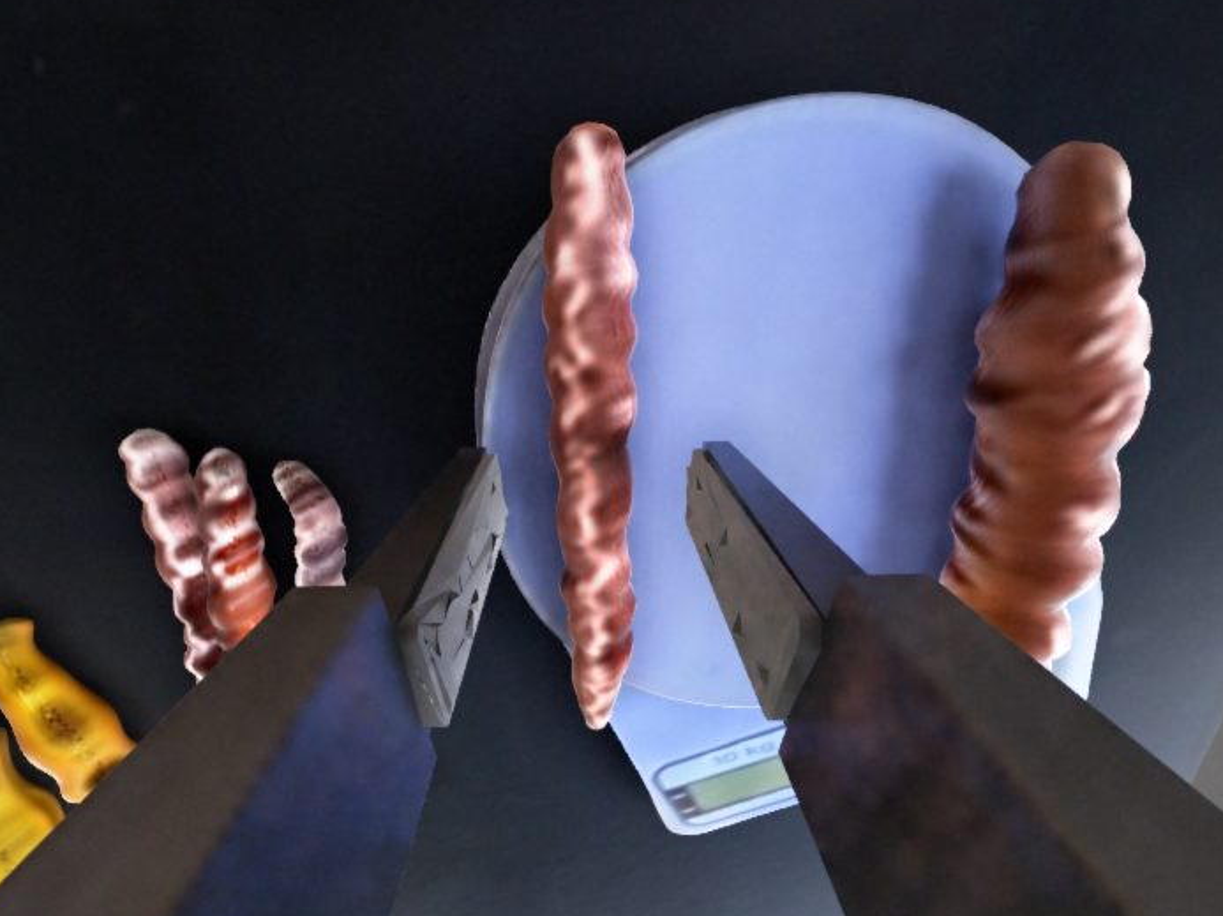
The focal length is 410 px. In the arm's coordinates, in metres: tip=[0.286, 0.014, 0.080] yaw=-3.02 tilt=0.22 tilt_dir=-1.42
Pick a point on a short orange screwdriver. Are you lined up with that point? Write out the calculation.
Short orange screwdriver: pixel (53, 703)
Where the gripper would land: (594, 482)
Error right in the image: about -0.197 m
Error up in the image: about -0.091 m
Image right, in the arm's axes = (cos(yaw), sin(yaw)) = (cos(-3.02), sin(-3.02)) = (-0.993, -0.121)
Image up, in the arm's axes = (-sin(yaw), cos(yaw)) = (0.121, -0.993)
Move = error right * image right + error up * image up = -0.197 * (-0.993, -0.121) + (-0.091) * (0.121, -0.993) = (0.185, 0.114) m
Target = tip + move = (0.286, 0.014) + (0.185, 0.114) = (0.471, 0.128) m
Distance to move = sqrt(0.185^2 + 0.114^2) = 0.217 m
Lined up (within 0.02 m)? 0.217 >= 0.02, so no
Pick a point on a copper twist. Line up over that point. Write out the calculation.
Copper twist: pixel (595, 217)
Where the gripper would land: (594, 482)
Error right in the image: about 0.001 m
Error up in the image: about 0.044 m
Image right, in the arm's axes = (cos(yaw), sin(yaw)) = (cos(-3.02), sin(-3.02)) = (-0.993, -0.121)
Image up, in the arm's axes = (-sin(yaw), cos(yaw)) = (0.121, -0.993)
Move = error right * image right + error up * image up = 0.001 * (-0.993, -0.121) + 0.044 * (0.121, -0.993) = (0.004, -0.044) m
Target = tip + move = (0.286, 0.014) + (0.004, -0.044) = (0.290, -0.030) m
Distance to move = sqrt(0.004^2 + (-0.044)^2) = 0.044 m
Lined up before the move (within 0.02 m)? 0.044 >= 0.02, so no
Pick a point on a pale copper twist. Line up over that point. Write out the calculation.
Pale copper twist: pixel (302, 484)
Where the gripper would land: (594, 482)
Error right in the image: about -0.092 m
Error up in the image: about -0.012 m
Image right, in the arm's axes = (cos(yaw), sin(yaw)) = (cos(-3.02), sin(-3.02)) = (-0.993, -0.121)
Image up, in the arm's axes = (-sin(yaw), cos(yaw)) = (0.121, -0.993)
Move = error right * image right + error up * image up = -0.092 * (-0.993, -0.121) + (-0.012) * (0.121, -0.993) = (0.090, 0.023) m
Target = tip + move = (0.286, 0.014) + (0.090, 0.023) = (0.376, 0.037) m
Distance to move = sqrt(0.090^2 + 0.023^2) = 0.093 m
Lined up before the move (within 0.02 m)? 0.093 >= 0.02, so no
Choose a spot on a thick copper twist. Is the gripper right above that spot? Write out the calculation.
Thick copper twist: pixel (1079, 277)
Where the gripper would land: (594, 482)
Error right in the image: about 0.077 m
Error up in the image: about 0.032 m
Image right, in the arm's axes = (cos(yaw), sin(yaw)) = (cos(-3.02), sin(-3.02)) = (-0.993, -0.121)
Image up, in the arm's axes = (-sin(yaw), cos(yaw)) = (0.121, -0.993)
Move = error right * image right + error up * image up = 0.077 * (-0.993, -0.121) + 0.032 * (0.121, -0.993) = (-0.073, -0.041) m
Target = tip + move = (0.286, 0.014) + (-0.073, -0.041) = (0.213, -0.027) m
Distance to move = sqrt((-0.073)^2 + (-0.041)^2) = 0.084 m
Lined up (within 0.02 m)? 0.084 >= 0.02, so no
